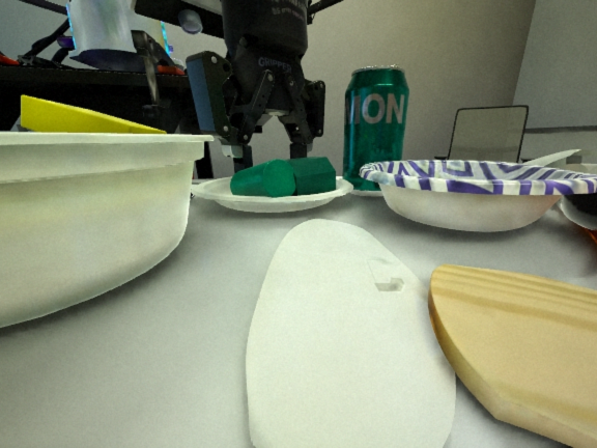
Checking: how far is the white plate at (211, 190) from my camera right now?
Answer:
approx. 247 mm
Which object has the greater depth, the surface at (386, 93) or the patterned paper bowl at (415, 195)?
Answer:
the surface at (386, 93)
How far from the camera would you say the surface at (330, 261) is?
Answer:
approx. 119 mm
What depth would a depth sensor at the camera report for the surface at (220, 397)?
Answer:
approx. 62 mm
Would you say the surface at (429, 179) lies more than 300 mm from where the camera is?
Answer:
no
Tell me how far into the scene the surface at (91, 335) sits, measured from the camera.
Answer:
approx. 86 mm
